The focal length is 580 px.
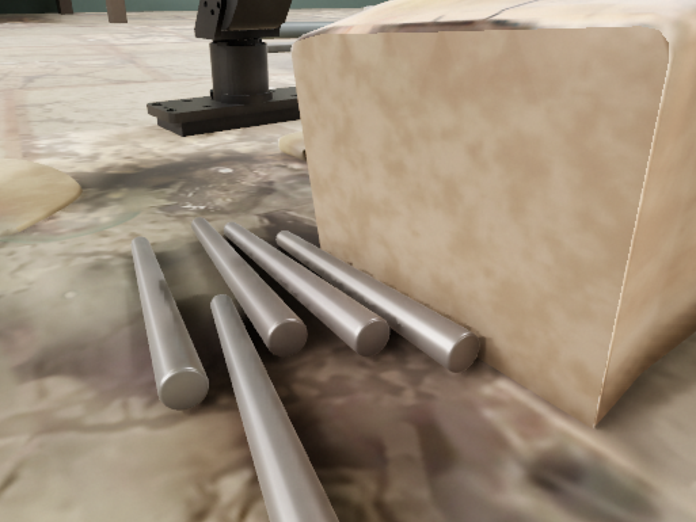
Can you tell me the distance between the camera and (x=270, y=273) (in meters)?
0.306

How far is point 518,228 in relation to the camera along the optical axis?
0.208 m

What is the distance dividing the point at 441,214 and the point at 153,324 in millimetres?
128

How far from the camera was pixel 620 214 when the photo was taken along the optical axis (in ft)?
0.572

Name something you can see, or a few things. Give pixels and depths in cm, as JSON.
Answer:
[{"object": "tapered metal rod", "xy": [291, 490], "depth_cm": 16.1}]

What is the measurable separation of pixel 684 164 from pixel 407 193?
104 mm

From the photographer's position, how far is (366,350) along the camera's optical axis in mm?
246

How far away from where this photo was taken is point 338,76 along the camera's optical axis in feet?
0.871

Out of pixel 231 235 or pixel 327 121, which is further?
pixel 231 235

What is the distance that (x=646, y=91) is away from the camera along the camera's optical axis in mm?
156

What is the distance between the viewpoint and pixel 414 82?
8.94 inches

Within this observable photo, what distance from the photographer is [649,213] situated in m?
0.178

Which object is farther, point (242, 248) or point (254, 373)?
point (242, 248)

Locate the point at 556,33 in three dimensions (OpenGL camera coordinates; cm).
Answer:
(6.1, 6.6, -17.2)

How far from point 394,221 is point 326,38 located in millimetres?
88

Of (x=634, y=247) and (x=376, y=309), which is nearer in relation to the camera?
(x=634, y=247)

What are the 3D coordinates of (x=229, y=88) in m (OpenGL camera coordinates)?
(-0.126, 0.184, -0.624)

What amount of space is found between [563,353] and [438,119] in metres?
0.098
